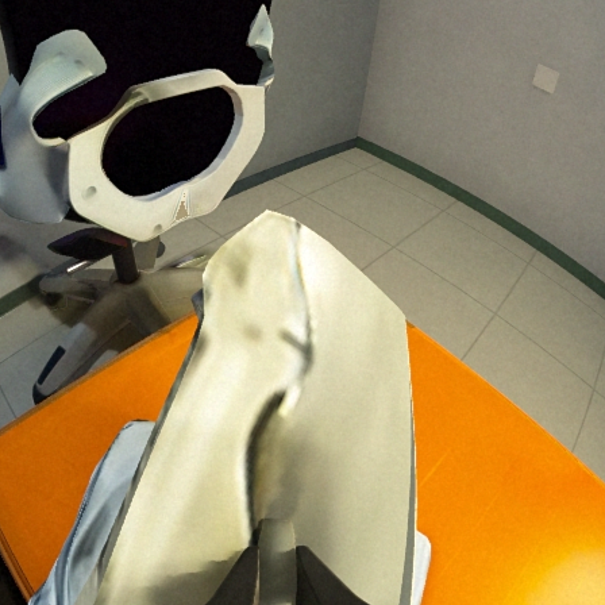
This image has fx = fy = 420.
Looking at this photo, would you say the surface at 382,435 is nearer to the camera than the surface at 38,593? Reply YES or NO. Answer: YES
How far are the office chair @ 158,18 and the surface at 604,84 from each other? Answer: 56.2 in
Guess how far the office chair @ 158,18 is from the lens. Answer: 14.4 in
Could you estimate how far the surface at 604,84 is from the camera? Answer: 40.9 in
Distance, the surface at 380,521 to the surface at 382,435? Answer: 1.3 in
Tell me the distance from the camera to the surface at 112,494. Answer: 9.2 in
